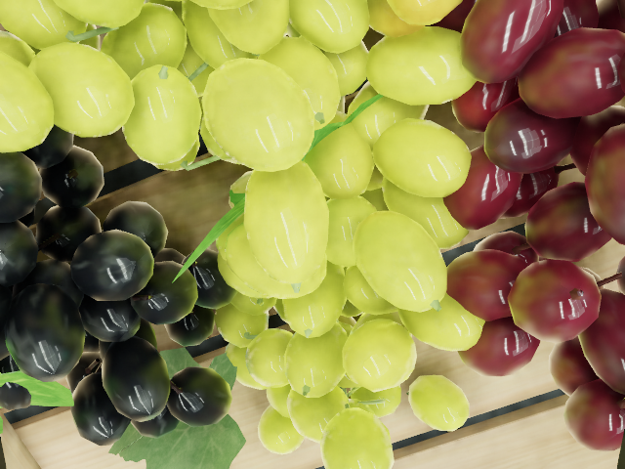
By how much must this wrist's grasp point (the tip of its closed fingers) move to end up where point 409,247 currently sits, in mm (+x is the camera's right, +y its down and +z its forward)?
(22, -20, 63)

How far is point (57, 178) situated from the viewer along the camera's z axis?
18.6 cm

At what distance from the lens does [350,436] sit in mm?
168

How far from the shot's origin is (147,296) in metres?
0.181

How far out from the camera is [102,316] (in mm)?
189

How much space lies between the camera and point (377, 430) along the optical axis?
0.172 m

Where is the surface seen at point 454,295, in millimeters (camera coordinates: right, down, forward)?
(36, 15, 172)

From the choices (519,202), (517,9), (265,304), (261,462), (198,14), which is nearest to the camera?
(517,9)

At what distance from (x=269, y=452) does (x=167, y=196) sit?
116 mm

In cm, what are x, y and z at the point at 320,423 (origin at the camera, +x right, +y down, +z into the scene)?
(0.2, 5.6, 20.1)

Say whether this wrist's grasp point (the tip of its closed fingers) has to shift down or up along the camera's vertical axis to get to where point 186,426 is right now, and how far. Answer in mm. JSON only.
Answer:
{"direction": "down", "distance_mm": 43}

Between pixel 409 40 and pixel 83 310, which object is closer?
pixel 409 40

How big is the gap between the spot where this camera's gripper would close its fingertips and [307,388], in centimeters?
9.8

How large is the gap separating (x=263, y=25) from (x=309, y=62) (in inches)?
0.50

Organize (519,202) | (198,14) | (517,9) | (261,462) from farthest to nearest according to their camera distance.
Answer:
(261,462) > (519,202) > (198,14) > (517,9)

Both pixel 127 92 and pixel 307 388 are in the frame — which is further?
pixel 307 388

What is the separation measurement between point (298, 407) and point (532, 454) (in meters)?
0.126

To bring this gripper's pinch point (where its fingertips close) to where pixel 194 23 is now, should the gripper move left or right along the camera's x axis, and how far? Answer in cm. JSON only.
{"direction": "left", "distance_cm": 2.8}

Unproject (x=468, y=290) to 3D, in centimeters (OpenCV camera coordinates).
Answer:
(3.8, 1.4, 16.7)

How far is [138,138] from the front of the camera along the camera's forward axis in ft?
0.522

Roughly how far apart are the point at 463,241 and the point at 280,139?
0.143 meters

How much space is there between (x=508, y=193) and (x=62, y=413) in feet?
0.660

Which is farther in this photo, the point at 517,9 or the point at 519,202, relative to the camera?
the point at 519,202

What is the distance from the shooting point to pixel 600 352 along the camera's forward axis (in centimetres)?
16.7

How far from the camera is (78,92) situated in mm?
137

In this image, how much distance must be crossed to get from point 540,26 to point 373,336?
83mm

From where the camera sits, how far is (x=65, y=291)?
0.576 feet
